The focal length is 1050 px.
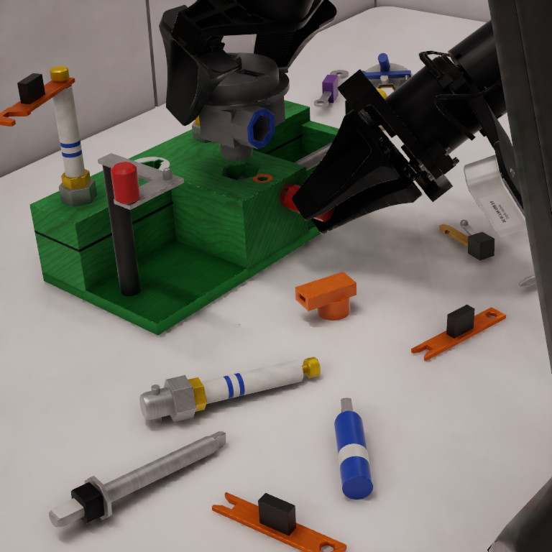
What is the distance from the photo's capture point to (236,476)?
1.862 feet

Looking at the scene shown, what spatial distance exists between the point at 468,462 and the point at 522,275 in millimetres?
204

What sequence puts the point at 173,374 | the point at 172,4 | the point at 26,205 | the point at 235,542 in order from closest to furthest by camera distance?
the point at 235,542, the point at 173,374, the point at 26,205, the point at 172,4

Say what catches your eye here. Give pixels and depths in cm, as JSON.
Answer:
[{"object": "shaft", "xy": [98, 504], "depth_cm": 53.2}, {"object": "white striped cylinder", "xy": [179, 393], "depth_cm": 59.9}, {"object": "flat orange bar", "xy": [286, 528], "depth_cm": 52.1}, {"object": "orange block", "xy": [329, 291], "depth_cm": 68.2}, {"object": "blue cylinder", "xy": [349, 448], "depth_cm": 55.8}]

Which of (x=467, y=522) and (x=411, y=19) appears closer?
(x=467, y=522)

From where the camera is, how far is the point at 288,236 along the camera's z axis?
30.11 inches

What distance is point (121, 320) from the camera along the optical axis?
708 millimetres

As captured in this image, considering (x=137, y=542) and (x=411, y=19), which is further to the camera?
(x=411, y=19)

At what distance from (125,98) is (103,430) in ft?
1.560

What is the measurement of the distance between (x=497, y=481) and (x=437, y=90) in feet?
0.869

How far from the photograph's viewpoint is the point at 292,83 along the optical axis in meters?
1.079

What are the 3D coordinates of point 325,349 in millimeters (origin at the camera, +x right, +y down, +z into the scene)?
(32, 47, 667)

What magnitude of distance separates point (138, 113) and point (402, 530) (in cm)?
60.5

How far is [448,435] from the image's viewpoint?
589 millimetres

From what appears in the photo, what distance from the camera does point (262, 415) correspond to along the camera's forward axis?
2.007 ft

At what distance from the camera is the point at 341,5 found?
1256mm

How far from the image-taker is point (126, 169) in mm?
602

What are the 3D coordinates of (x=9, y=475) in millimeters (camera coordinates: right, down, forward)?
(-146, 109, 577)
